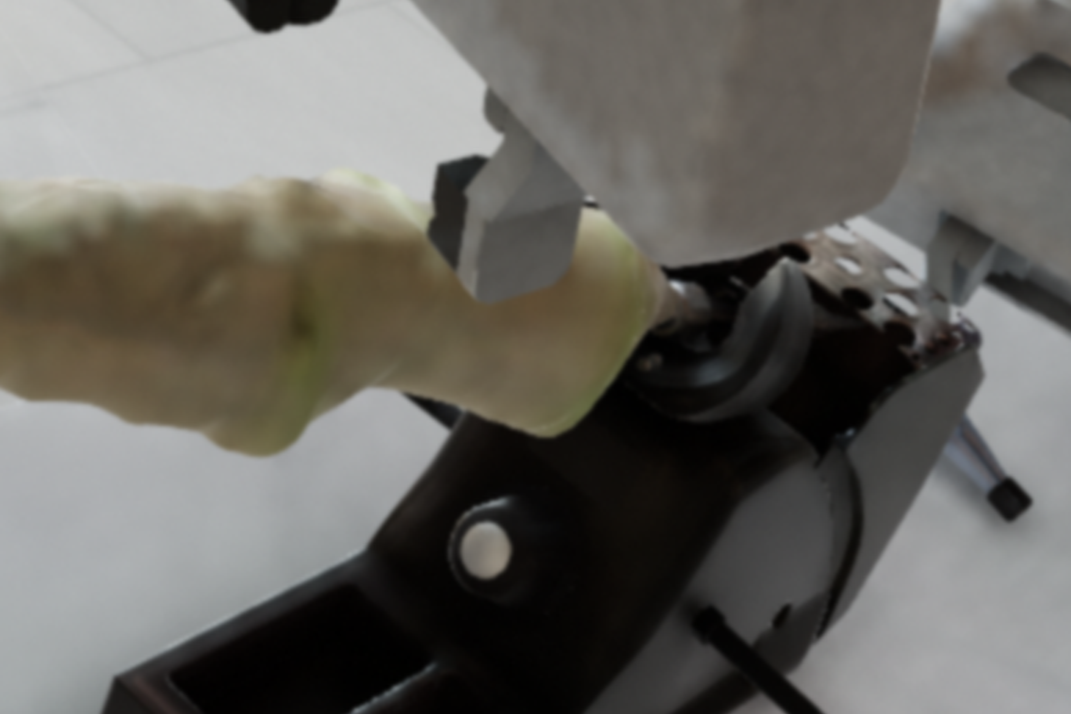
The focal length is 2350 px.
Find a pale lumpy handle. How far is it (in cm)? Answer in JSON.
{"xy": [208, 303], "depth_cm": 35.7}
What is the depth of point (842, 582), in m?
0.526
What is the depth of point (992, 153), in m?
0.616
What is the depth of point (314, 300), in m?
0.370
